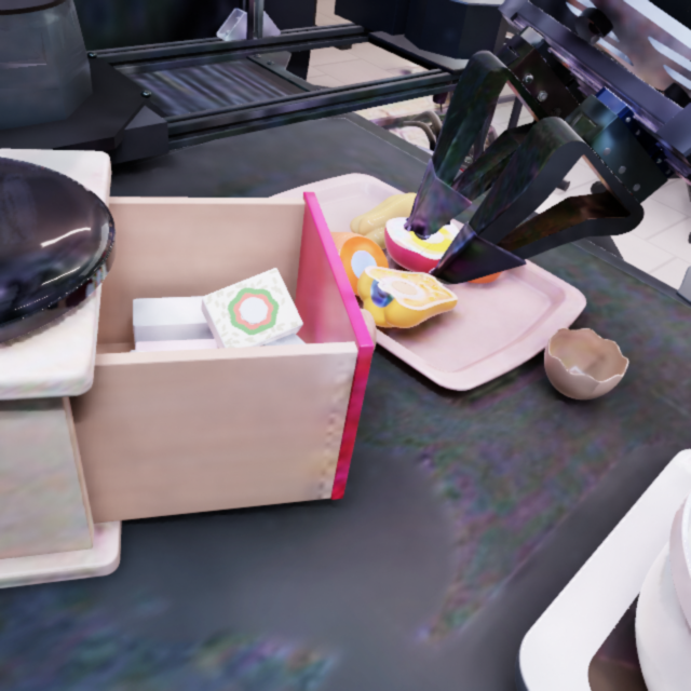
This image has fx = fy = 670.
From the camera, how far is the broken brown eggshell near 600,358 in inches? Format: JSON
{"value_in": 15.0}

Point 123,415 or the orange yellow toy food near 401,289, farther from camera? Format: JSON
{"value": "orange yellow toy food near 401,289"}

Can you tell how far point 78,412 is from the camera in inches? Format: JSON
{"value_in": 9.0}

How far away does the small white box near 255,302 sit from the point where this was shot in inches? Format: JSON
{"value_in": 11.7}

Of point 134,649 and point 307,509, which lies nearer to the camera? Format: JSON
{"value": "point 134,649"}

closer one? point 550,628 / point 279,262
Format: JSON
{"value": "point 550,628"}

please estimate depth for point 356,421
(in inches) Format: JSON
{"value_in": 10.3}

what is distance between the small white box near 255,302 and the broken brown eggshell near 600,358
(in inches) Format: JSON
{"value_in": 8.1}

